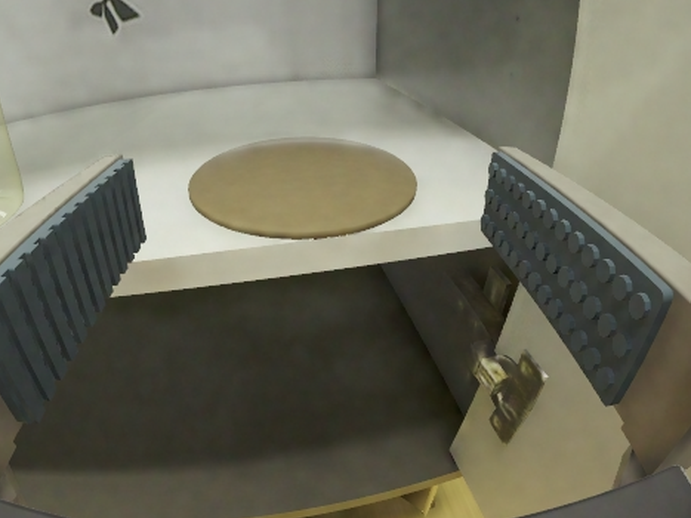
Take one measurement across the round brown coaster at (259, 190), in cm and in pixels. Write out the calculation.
Actual size ≈ 9.5 cm
Edge pixels: (187, 187), (417, 187)
Size in pixels = 417 − 187 = 230 px
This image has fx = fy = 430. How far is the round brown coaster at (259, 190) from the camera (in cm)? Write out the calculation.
Depth = focal length × actual size ÷ size in pixels = 430 × 9.5 ÷ 230 = 17.8 cm
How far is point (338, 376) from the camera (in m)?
0.327
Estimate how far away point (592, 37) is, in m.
0.110
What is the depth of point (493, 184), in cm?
8.4
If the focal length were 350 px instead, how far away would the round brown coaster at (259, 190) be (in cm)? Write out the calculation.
Depth = focal length × actual size ÷ size in pixels = 350 × 9.5 ÷ 230 = 14.5 cm
